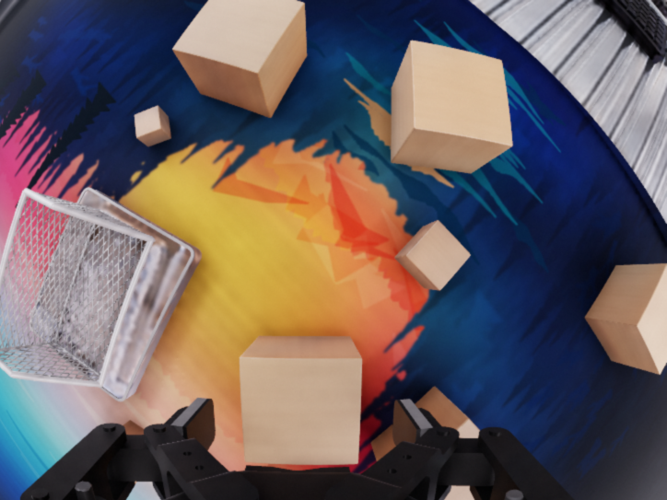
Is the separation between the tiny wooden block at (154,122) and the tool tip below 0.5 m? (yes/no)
Yes
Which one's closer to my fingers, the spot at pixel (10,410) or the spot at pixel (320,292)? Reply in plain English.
Among the spot at pixel (10,410) and the spot at pixel (320,292), the end effector's fingertips are closer to the spot at pixel (320,292).
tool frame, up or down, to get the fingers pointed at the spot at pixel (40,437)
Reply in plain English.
In gripper coordinates, the vertical direction toward the spot at pixel (40,437) is down.
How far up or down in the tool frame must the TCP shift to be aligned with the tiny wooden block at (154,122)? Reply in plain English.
In the tool frame, the vertical correction needed to align with the tiny wooden block at (154,122) is 0.172 m up.
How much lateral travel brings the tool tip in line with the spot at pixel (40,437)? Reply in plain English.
The lateral shift required before the jaws line up with the spot at pixel (40,437) is 0.243 m left.
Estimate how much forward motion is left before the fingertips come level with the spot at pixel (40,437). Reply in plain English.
The forward offset of the spot at pixel (40,437) from the gripper's fingertips along the tool axis is 0.067 m.
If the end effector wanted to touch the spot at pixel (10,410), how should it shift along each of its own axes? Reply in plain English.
In the tool frame, the offset from the fingertips to the spot at pixel (10,410) is 0.281 m left, 0.062 m down and 0.067 m forward.
